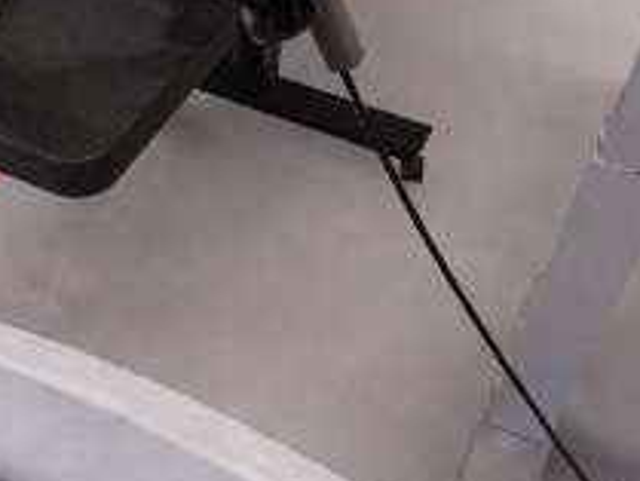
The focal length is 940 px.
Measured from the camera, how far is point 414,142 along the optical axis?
1.44 m

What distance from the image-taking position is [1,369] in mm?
164

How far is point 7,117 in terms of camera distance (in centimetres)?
38.4

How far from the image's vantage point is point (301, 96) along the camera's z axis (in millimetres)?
1487

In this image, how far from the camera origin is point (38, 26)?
43.1 centimetres

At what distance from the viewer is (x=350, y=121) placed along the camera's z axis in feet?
4.78
